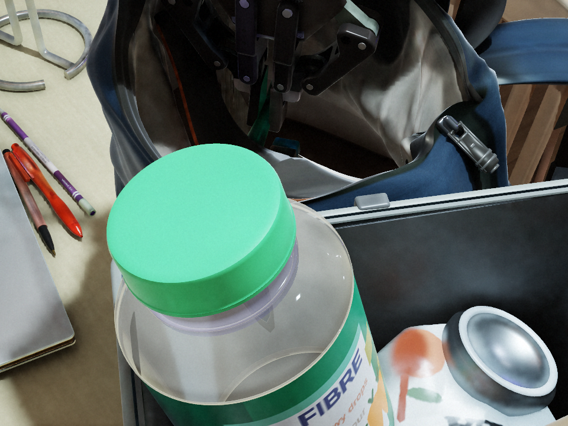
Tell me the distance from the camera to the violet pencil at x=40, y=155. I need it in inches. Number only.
34.3
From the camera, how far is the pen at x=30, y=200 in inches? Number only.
32.6
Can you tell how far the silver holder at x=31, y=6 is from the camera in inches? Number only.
36.4
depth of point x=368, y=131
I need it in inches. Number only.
24.9
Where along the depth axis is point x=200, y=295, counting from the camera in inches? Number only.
10.3
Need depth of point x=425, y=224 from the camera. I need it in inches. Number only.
14.5
